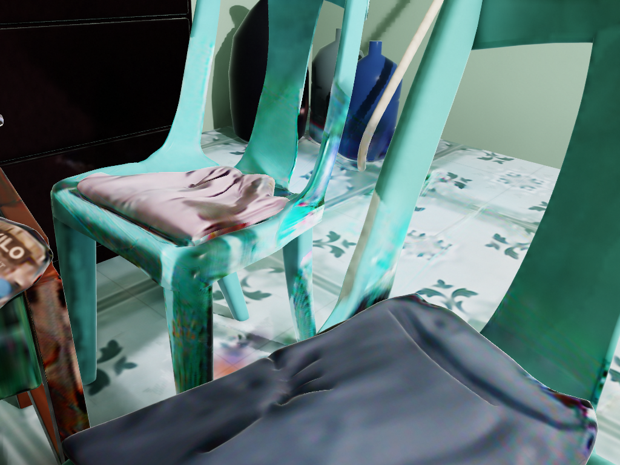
The teal plastic chair near (297, 217) is less than 1200 mm from camera, true? (Y/N)
Answer: Y
Can you estimate how far the teal plastic chair near (297, 217) is from the pink cloth near (151, 195)?
Answer: 227 mm
From the camera, how far is the pink cloth near (151, 195)?
Answer: 822 mm
Tell me how far into the scene pixel (562, 378) sits, measured from the camera.
Answer: 498 mm
How much distance separates the camera from pixel (304, 395)?
Answer: 366 mm
Seen from the camera, which is farther off, pixel (568, 215) or pixel (126, 459)?
Answer: Pixel (568, 215)
Distance from pixel (147, 411) to pixel (562, 378)?
Answer: 361 mm
If you stretched a string from pixel (126, 459) straight to pixel (301, 247), how long would it be?
Answer: 660 mm
